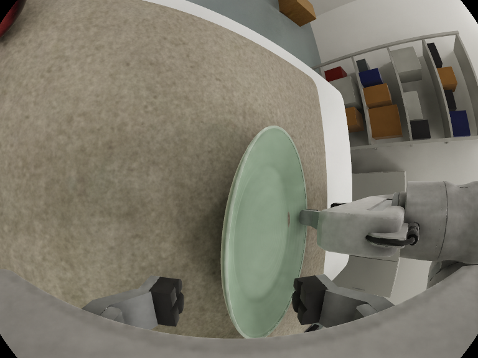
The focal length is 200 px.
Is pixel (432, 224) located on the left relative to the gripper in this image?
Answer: no
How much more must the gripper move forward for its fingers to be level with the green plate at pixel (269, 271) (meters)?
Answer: Something like 0.087m.
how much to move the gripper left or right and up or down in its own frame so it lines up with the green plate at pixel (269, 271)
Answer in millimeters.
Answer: You'd move 31mm to the right and 32mm down.
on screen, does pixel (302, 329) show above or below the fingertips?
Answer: Pixel (302, 329) appears below the fingertips in the photo.
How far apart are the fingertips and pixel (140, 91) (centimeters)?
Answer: About 13.8cm from pixel (140, 91).
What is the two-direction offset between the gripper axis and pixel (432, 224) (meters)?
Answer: The gripper should go 0.177m to the right and 0.013m up.
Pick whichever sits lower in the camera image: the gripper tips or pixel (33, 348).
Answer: Pixel (33, 348) is lower in the camera image.
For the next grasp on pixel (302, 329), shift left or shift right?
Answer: Confirmed: right.
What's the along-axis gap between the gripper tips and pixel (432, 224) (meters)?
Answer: Estimated 0.027m.
